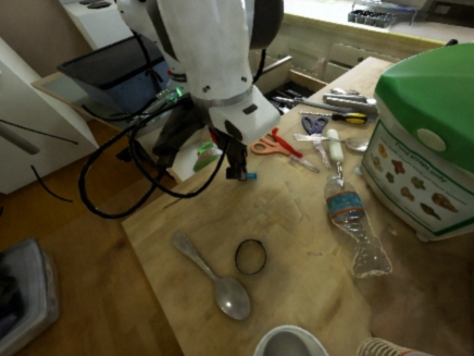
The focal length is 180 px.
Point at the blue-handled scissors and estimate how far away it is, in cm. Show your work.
Position in the image: (316, 126)
Edges: (302, 125), (323, 126)
Size in the image = sqrt((323 - 302)**2 + (126 - 125)**2) = 21 px
Physical size ~ 6.1 cm
Distance = focal length * physical size / size in the image = 180 * 6.1 / 21 = 52.3 cm
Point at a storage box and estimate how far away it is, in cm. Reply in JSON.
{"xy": [33, 262], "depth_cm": 103.8}
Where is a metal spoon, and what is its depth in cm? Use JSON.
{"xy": [231, 287], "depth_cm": 29.8}
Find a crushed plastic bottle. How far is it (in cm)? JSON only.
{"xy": [347, 198], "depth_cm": 32.2}
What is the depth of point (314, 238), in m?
0.341
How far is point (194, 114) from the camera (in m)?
0.278
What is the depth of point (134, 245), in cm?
35.0
